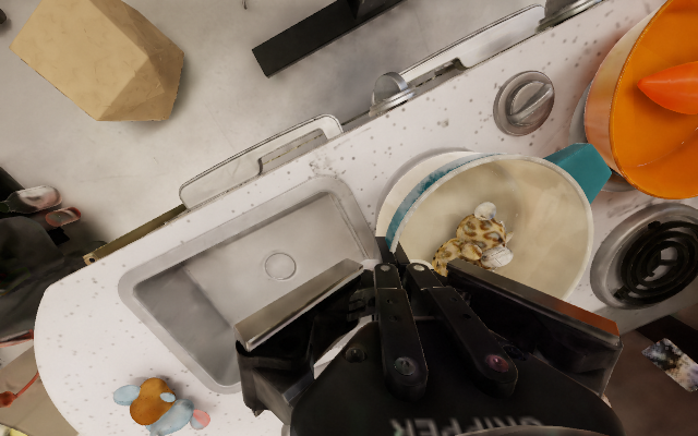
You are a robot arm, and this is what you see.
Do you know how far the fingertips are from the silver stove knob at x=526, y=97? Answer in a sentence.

The Euclidean distance from the gripper fingertips to the silver stove knob at x=526, y=97 is 184 mm.

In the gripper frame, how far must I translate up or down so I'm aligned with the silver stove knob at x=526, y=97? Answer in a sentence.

The up/down offset of the silver stove knob at x=526, y=97 from the tool axis, in gripper coordinates, is 96 mm up.

